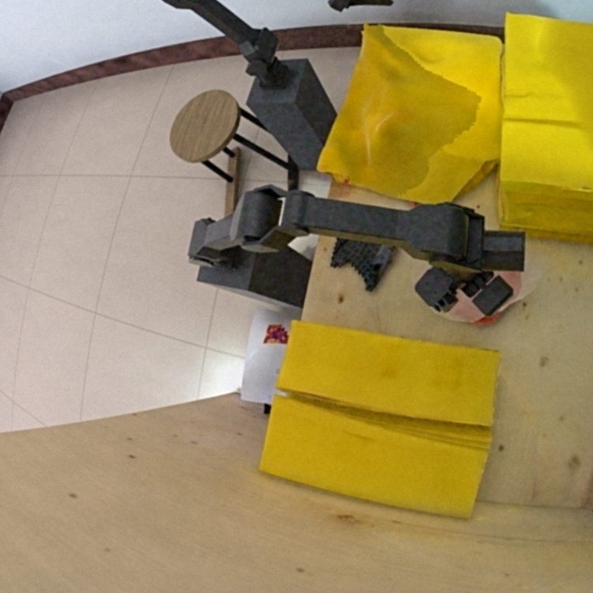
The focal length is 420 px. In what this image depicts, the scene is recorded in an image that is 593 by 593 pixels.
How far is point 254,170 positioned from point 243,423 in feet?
2.861

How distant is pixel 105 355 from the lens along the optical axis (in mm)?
1577

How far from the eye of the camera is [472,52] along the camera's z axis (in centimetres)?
67.8

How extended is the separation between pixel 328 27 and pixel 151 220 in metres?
1.002

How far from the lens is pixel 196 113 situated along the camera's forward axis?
119.0 cm

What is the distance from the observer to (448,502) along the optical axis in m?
0.589

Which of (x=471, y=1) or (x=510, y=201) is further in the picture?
(x=471, y=1)

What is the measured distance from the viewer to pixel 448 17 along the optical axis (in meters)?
1.083

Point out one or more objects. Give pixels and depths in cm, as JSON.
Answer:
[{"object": "stool", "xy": [212, 122], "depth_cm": 115.7}]

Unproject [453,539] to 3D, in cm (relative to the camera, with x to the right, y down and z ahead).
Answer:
(21.2, 36.6, 51.0)

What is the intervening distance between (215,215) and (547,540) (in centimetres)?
136.3

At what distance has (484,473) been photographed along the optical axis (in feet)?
2.156

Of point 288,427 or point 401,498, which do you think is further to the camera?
point 288,427

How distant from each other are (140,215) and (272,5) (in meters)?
0.963

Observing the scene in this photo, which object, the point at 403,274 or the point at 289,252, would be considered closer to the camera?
the point at 403,274

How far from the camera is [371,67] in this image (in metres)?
0.778

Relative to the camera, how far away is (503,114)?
53.9cm

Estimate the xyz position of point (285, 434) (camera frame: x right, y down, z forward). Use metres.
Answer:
(-0.025, 0.241, 0.705)
